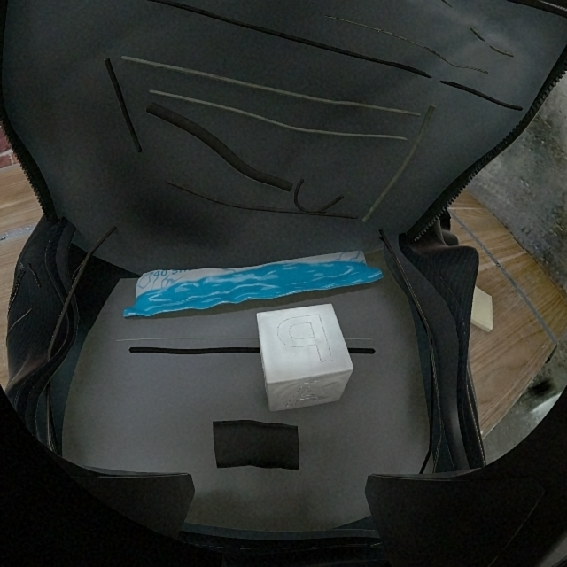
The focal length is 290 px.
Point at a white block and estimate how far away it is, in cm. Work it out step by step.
Position in the image: (322, 370)
Endpoints: (262, 362), (347, 350)
Span in the image = √((347 − 262)² + (362 − 350)²) = 86 px
Physical span ≈ 5.3 cm
Depth = focal length × physical span / span in the image = 290 × 5.3 / 86 = 17.9 cm
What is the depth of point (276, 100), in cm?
12.4
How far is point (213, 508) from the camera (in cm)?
14.3
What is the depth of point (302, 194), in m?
0.180
